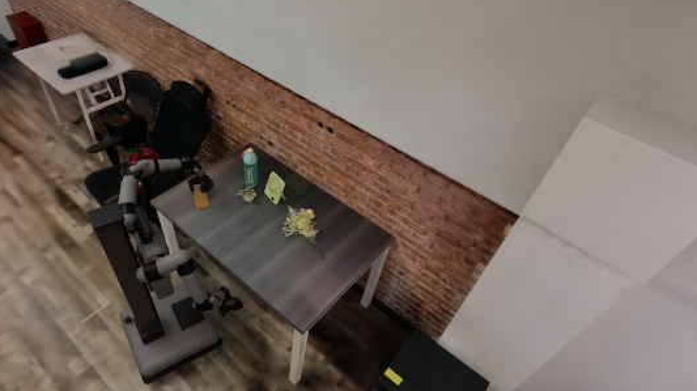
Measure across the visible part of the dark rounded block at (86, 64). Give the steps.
Actual span ≈ 44.3 cm
Endpoints: (60, 76), (110, 55)
Span in pixels = sqrt((110 - 60)^2 + (76 - 55)^2) = 54 px
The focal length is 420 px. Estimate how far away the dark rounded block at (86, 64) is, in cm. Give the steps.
Distance = focal length * actual span / span in pixels = 420 * 44.3 / 54 = 344.6 cm
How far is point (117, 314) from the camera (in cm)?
278.7
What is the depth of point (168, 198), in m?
2.512
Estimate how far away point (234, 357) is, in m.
2.657
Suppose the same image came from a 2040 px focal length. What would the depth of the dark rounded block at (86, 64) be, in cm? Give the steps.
Distance = focal length * actual span / span in pixels = 2040 * 44.3 / 54 = 1673.6 cm
